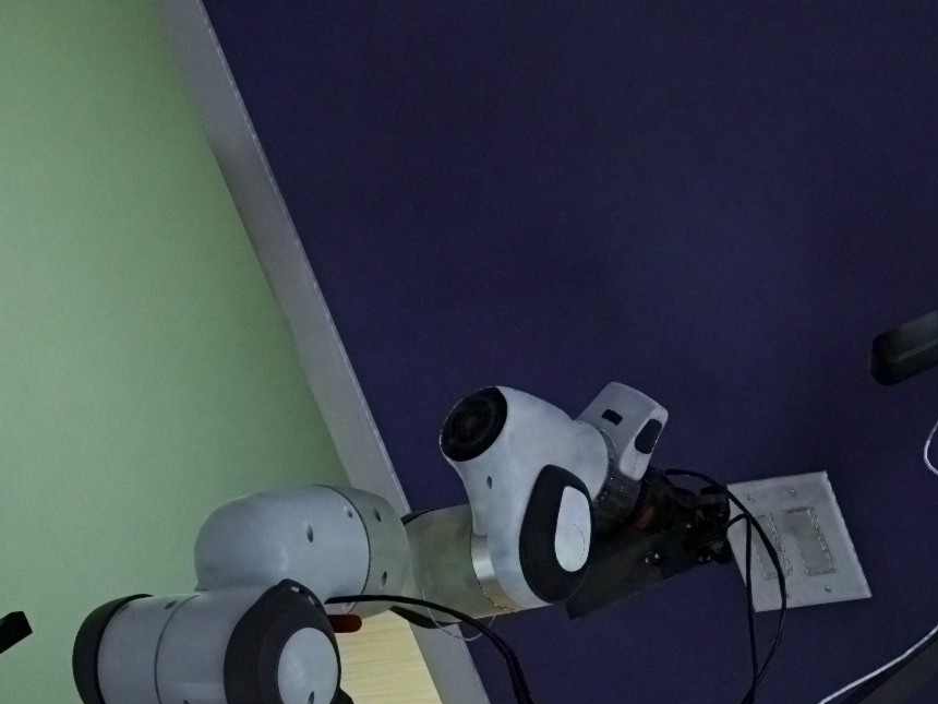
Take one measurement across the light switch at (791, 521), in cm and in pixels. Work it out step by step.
Physical span ≈ 12.6 cm
Endpoints: (775, 477), (822, 603)
Span in the image = √((822 - 775)² + (603 - 477)²) = 134 px
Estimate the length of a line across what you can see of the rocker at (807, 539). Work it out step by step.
Physical span ≈ 6.3 cm
Endpoints: (796, 509), (819, 571)
Span in the image = √((819 - 796)² + (571 - 509)²) = 66 px
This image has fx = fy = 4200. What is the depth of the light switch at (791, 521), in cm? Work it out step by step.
Depth = focal length · physical span / span in the image = 4200 · 12.6 / 134 = 394.9 cm
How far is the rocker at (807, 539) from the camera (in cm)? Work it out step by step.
Depth = focal length · physical span / span in the image = 4200 · 6.3 / 66 = 400.9 cm
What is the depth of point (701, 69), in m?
3.61
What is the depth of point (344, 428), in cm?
404.8
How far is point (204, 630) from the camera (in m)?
3.10
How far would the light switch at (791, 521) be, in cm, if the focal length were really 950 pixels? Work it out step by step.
Depth = focal length · physical span / span in the image = 950 · 12.6 / 134 = 89.3 cm
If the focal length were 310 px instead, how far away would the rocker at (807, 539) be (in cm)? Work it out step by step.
Depth = focal length · physical span / span in the image = 310 · 6.3 / 66 = 29.6 cm
